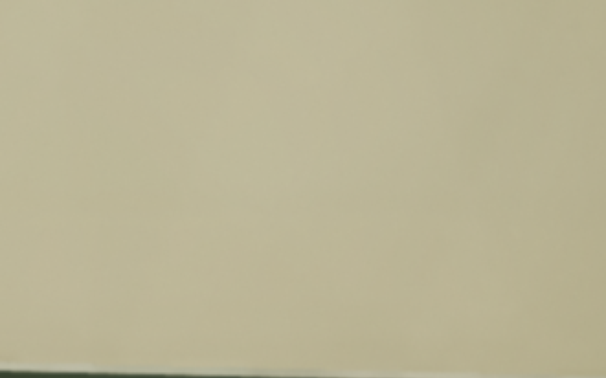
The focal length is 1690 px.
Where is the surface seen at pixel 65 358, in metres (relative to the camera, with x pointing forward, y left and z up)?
(0.024, 0.003, -0.002)

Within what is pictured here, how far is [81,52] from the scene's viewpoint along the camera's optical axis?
22 millimetres

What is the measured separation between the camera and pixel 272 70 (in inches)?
0.86

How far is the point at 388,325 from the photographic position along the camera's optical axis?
2.4 centimetres

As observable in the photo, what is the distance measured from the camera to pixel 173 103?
22mm

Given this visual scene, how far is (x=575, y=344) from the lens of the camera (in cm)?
2.5

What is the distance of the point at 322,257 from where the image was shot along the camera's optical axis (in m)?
0.024

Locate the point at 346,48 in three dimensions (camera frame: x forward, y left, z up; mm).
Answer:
(22, -1, 2)

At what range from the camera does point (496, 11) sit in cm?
2.2

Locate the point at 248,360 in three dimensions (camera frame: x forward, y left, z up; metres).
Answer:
(0.024, 0.001, -0.002)

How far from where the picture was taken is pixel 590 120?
0.89 inches

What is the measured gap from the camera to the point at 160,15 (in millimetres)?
21
